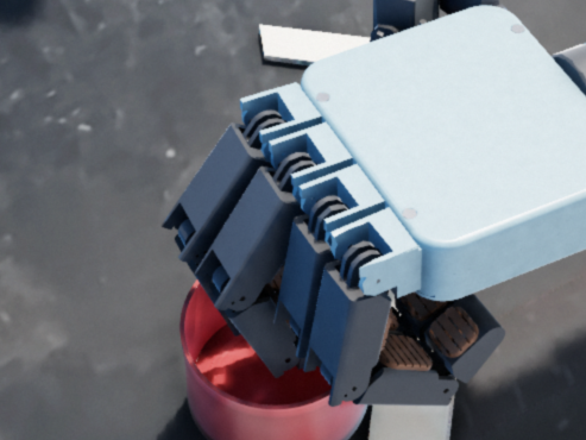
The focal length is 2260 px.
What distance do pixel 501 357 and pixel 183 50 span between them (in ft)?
0.665

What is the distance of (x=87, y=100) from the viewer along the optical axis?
100.4 cm

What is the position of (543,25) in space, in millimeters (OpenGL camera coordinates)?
(114, 89, -1028)

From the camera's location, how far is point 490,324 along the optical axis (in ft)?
2.727

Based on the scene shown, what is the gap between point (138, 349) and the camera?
0.949m

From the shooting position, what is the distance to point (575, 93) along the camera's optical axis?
82.3cm

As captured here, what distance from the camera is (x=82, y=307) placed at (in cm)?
95.7

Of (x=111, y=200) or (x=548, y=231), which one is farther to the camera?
(x=111, y=200)

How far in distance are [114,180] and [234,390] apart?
0.409 ft

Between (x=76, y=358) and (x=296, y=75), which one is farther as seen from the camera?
(x=296, y=75)

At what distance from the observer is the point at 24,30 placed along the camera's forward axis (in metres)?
1.021

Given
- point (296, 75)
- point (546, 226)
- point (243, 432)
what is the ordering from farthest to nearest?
point (296, 75) → point (243, 432) → point (546, 226)

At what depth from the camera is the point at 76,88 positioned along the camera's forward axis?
39.64 inches

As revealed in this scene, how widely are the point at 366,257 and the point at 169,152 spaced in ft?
0.774

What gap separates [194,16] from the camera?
3.366ft

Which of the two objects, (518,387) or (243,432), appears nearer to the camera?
(243,432)

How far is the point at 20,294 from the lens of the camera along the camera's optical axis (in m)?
0.959

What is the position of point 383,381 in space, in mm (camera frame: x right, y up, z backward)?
(32, -58, -814)

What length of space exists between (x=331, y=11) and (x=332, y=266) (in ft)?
0.871

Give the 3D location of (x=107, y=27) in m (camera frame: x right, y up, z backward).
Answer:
(-0.084, 0.087, -1.022)

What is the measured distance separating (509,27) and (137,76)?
0.726 feet

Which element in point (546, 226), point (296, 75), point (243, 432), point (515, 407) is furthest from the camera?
point (296, 75)

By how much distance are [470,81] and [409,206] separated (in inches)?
2.69
